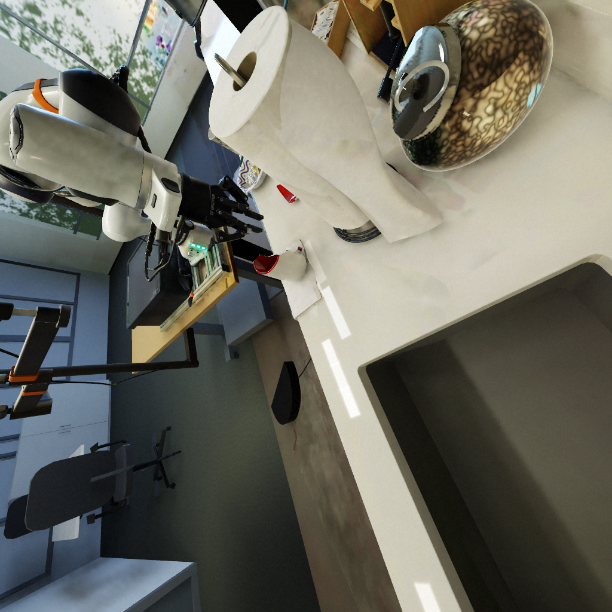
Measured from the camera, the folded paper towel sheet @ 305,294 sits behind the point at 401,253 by 13.6 centimetres.
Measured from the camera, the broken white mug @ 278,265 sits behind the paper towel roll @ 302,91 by 27.8 centimetres.
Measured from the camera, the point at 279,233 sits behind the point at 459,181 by 29.0 centimetres.
